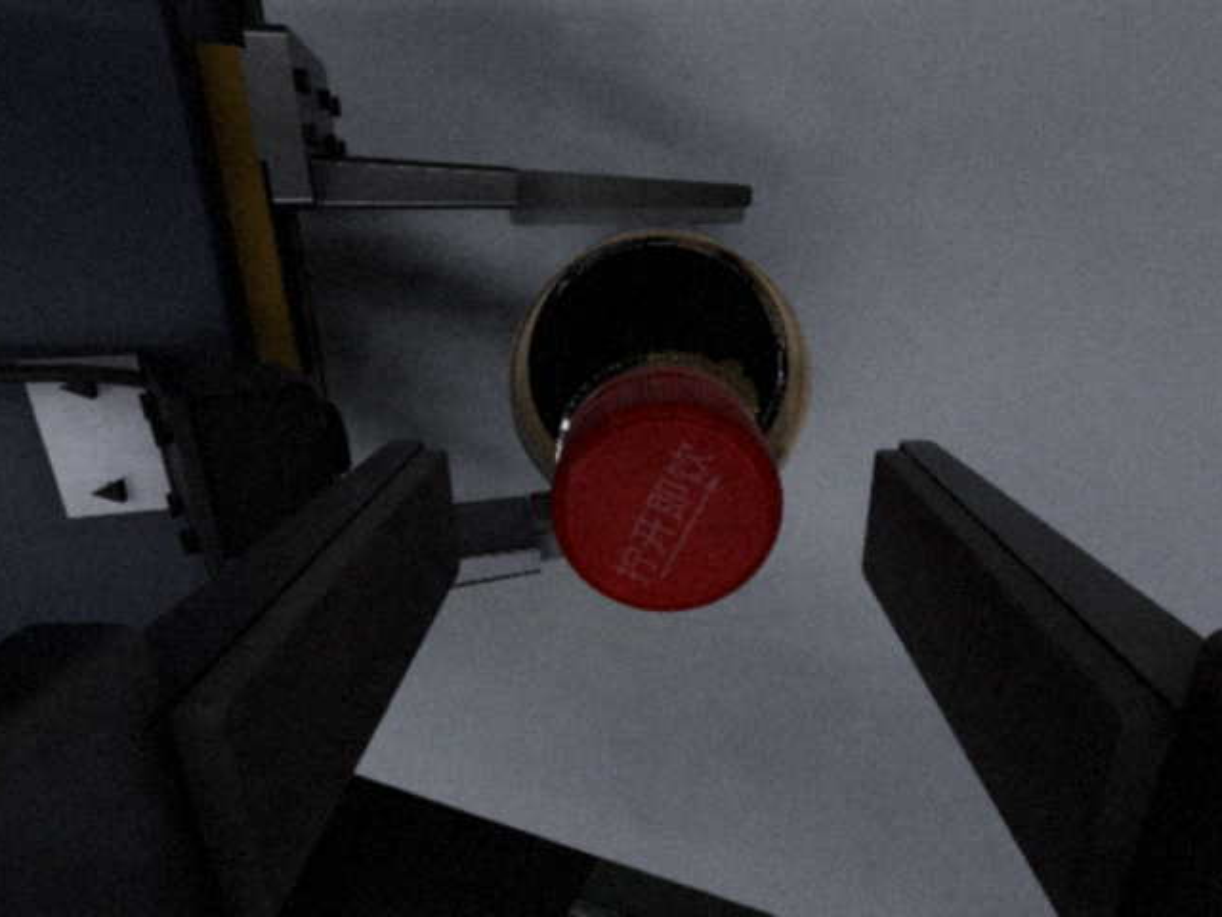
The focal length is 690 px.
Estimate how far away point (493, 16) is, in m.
0.206
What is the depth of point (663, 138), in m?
0.217
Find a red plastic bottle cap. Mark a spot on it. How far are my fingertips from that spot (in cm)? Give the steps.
Where the fingertips would meet: pixel (660, 511), depth ~ 8.9 cm
Red plastic bottle cap: pixel (634, 461), depth ~ 8.2 cm
Forward = object depth - fingertip depth = 8.2 - 8.9 = -0.7 cm
Right of the fingertips ~ -0.3 cm
Down from the fingertips ~ -0.6 cm
Distance = sqrt(forward**2 + right**2 + down**2) = sqrt((-0.7)**2 + (-0.3)**2 + (-0.6)**2) = 1.0 cm
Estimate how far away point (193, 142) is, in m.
0.107
